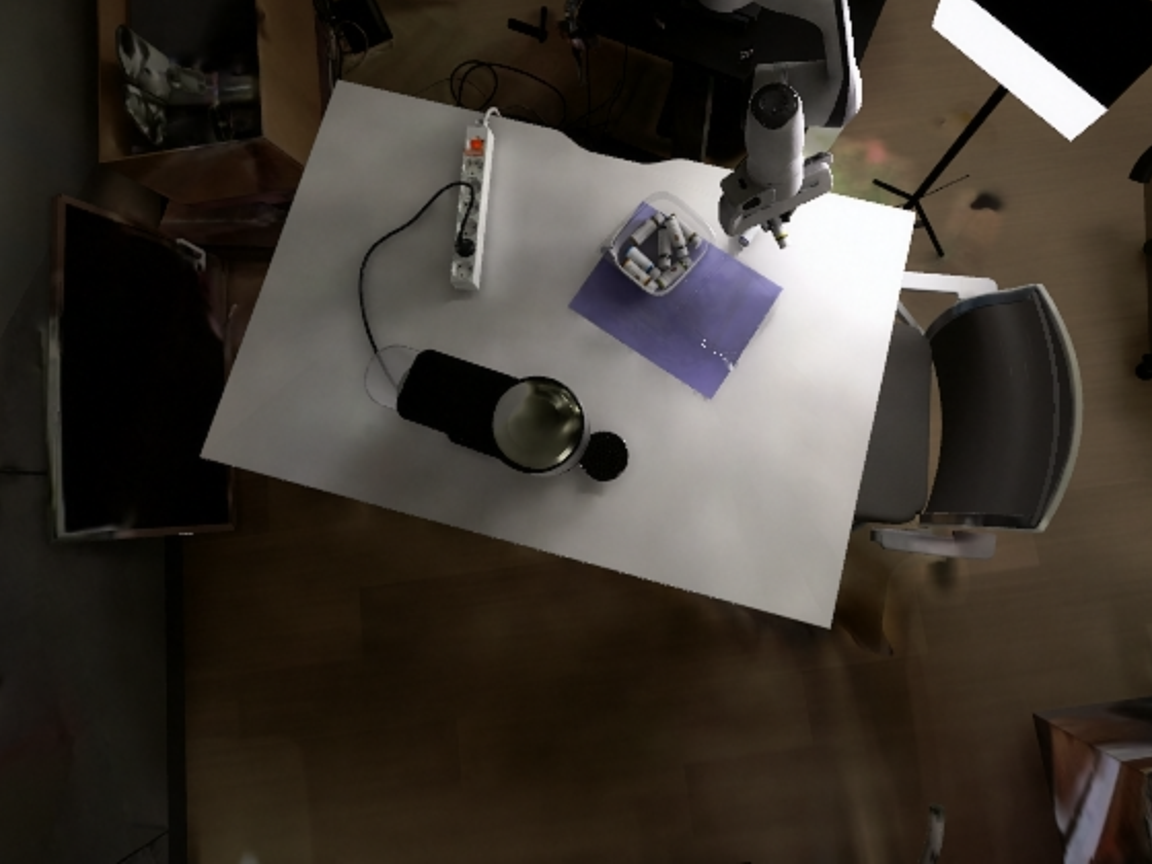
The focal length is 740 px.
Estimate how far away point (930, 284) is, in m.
1.486
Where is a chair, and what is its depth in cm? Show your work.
Pixel: (1000, 342)
Edge pixels: (950, 557), (1005, 290)
Size in pixels = √((1005 - 950)² + (557 - 290)²) = 273 px
Real size ≈ 50.7 cm
Distance = focal length × real size / size in pixels = 740 × 50.7 / 273 = 137.4 cm
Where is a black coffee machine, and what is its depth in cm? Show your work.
Pixel: (463, 406)
Edge pixels: (409, 370), (585, 446)
Size in pixels = √((585 - 409)² + (446 - 370)²) = 192 px
Real size ≈ 28.8 cm
Distance = focal length × real size / size in pixels = 740 × 28.8 / 192 = 111.0 cm
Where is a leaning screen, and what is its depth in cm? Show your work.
Pixel: (128, 478)
Edge pixels: (140, 222), (140, 536)
Size in pixels = 536 - 222 = 314 px
Real size ≈ 82.6 cm
Distance = focal length × real size / size in pixels = 740 × 82.6 / 314 = 194.7 cm
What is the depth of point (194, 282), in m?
2.118
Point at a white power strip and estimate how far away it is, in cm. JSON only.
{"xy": [461, 266], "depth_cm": 142.2}
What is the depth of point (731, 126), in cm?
225.7
